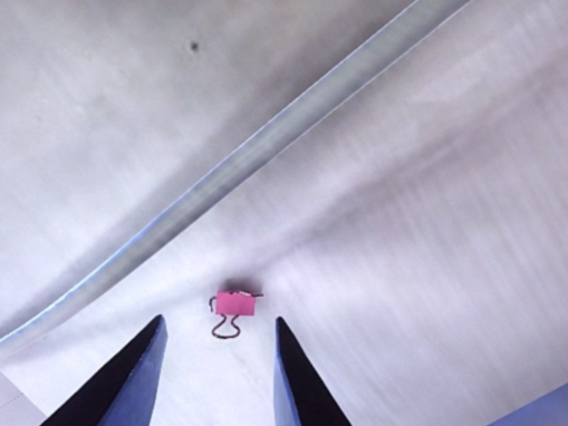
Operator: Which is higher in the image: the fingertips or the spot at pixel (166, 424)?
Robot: the fingertips
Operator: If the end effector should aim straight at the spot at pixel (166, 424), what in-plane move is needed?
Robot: 3.1 centimetres left; 7.4 centimetres down
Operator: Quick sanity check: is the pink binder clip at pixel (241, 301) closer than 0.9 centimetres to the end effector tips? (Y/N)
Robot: N
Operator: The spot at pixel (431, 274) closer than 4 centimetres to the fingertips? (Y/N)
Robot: N
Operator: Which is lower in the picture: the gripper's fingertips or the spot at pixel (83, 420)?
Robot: the spot at pixel (83, 420)
